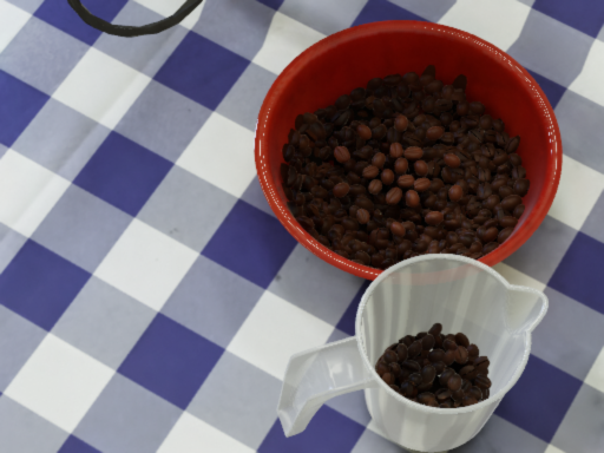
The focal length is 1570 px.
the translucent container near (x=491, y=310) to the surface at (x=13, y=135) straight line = 29.6 cm
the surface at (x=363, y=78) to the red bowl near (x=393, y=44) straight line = 2.8 cm
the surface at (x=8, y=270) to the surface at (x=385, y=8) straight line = 27.4 cm
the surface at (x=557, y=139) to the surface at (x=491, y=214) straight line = 5.5 cm
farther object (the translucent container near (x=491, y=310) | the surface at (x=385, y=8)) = the surface at (x=385, y=8)
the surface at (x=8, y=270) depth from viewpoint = 85.6 cm
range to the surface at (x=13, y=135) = 89.5 cm
